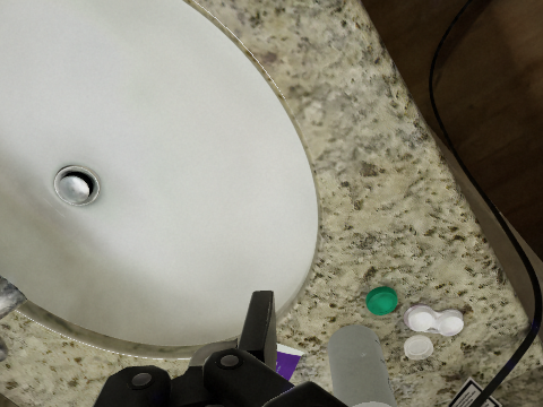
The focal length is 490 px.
What's the remaining forward stroke to the point at <380, 41>? Measure in mm. 256 millimetres
Are the gripper fingertips closer than 490 millimetres to the point at <381, 156>? yes
How much lateral travel brings the tool tip in line with the point at <459, 354>? Measure in mm. 140 millimetres right
Using the camera on the wrist, should the hand be nudged up or down to point right at the point at <380, 41>? up
